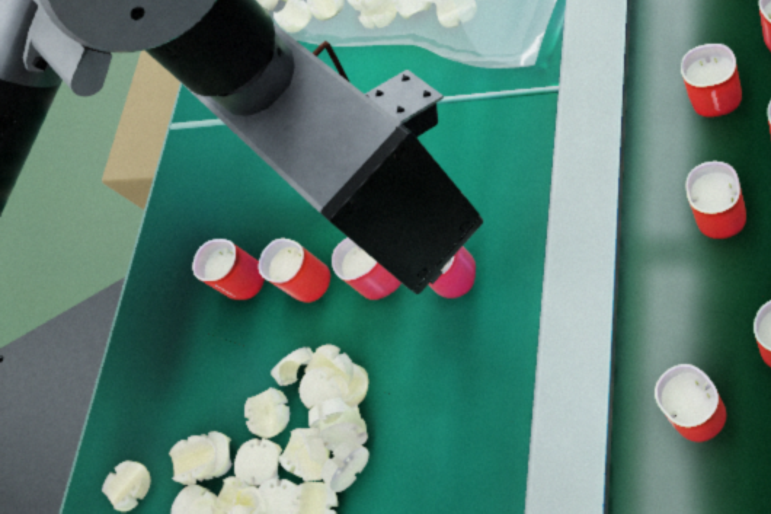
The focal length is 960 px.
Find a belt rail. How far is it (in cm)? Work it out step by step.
Pixel: (579, 267)
Edges: (552, 162), (623, 167)
Size in pixels = √((623 − 552)² + (167 − 162)²) = 71 px
Physical size ≈ 4.3 cm
Depth = focal length × physical size ÷ size in pixels = 960 × 4.3 ÷ 71 = 58.1 cm
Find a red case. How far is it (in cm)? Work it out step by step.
Pixel: (722, 207)
Edges: (707, 162), (724, 238)
Size in pixels = √((724 − 707)² + (238 − 162)²) = 78 px
Physical size ≈ 4.4 cm
Depth = focal length × physical size ÷ size in pixels = 960 × 4.4 ÷ 78 = 54.2 cm
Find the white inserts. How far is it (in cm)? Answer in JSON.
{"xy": [333, 2], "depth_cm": 69.6}
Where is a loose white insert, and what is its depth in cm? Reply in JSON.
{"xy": [185, 462], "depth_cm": 56.0}
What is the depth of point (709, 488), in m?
0.472
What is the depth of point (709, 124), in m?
0.561
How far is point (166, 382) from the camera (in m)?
0.602
